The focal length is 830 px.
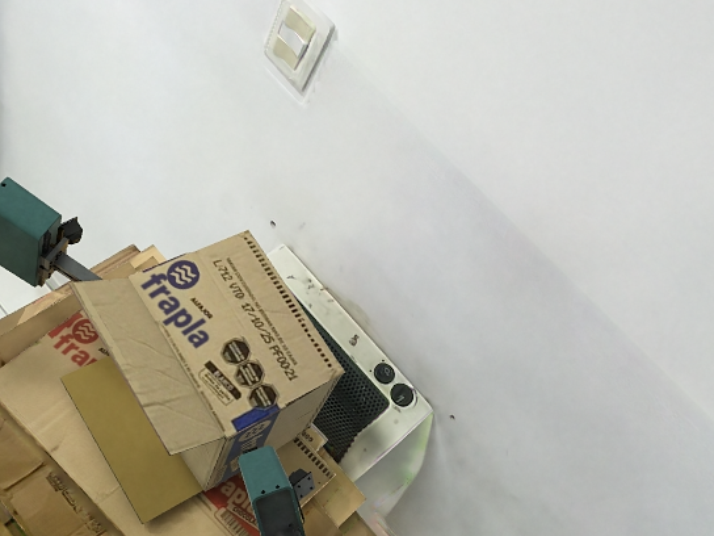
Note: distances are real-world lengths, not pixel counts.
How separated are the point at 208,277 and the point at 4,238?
241 millimetres

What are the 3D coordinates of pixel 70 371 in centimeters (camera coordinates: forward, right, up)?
(112.3, -39.6, -14.2)

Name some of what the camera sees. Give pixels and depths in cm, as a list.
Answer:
- brown cardboard box [181,326]: 97.1 cm

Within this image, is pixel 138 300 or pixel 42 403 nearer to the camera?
pixel 138 300

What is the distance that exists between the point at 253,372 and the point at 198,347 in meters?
0.071

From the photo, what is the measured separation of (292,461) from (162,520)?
0.195 meters

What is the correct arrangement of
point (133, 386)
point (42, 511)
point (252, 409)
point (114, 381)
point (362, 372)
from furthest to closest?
point (362, 372)
point (114, 381)
point (42, 511)
point (252, 409)
point (133, 386)

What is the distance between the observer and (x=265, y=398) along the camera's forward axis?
956mm

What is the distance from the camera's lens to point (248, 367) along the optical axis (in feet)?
3.184

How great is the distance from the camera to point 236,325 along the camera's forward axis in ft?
3.263

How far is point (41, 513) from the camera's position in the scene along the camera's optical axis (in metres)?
1.034

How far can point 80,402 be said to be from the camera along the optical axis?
1077mm

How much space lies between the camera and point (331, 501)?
3.888ft

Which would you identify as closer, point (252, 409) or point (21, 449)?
point (252, 409)

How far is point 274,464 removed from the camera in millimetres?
888

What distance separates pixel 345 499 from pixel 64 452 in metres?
0.401

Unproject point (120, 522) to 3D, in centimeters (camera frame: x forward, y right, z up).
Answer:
(103.6, -30.4, -32.5)

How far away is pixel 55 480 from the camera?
1058 millimetres
